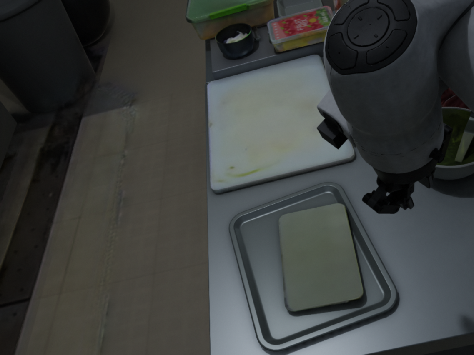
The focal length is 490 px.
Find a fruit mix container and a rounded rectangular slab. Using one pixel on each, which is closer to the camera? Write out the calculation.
Fruit mix container: at (290, 30), depth: about 127.3 cm
Rounded rectangular slab: at (308, 278), depth: about 82.2 cm
Compare the depths: 82.2 < 127.3
Closer: rounded rectangular slab
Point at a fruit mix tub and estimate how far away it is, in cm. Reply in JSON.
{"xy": [322, 37], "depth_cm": 126.3}
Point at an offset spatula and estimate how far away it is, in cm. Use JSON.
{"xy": [469, 131], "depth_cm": 93.0}
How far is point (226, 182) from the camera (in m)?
1.031
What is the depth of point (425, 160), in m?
0.474
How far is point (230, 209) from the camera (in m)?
0.993
